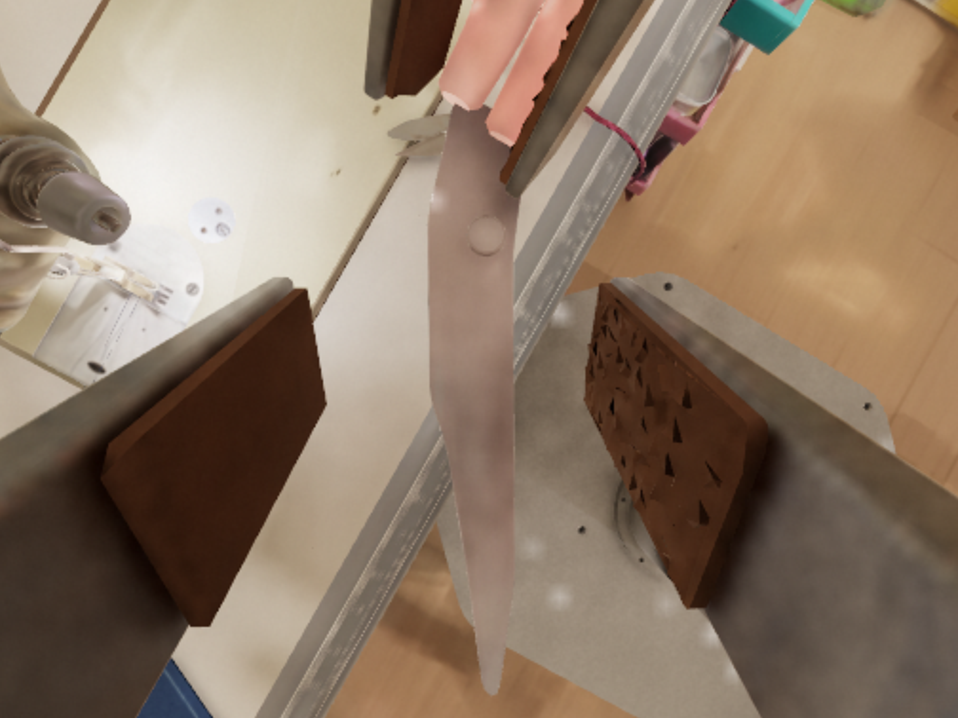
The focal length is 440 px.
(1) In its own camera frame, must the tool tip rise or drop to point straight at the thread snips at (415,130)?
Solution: Up.
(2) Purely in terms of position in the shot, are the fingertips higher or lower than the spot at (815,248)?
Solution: In the shot, the fingertips appear lower than the spot at (815,248).
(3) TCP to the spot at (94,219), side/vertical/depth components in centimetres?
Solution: Should be 10.1 centimeters left, 1.7 centimeters up and 5.6 centimeters forward.
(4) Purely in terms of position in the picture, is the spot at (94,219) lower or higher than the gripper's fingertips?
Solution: In the picture, the spot at (94,219) appears higher than the gripper's fingertips.
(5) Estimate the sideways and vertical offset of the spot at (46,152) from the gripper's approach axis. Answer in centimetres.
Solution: The in-plane displacement from the gripper axis to the spot at (46,152) amounts to 11.1 centimeters left and 3.3 centimeters up.
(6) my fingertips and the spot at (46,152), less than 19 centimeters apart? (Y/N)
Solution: Y
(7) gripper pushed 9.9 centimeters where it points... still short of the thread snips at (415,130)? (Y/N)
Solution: Y
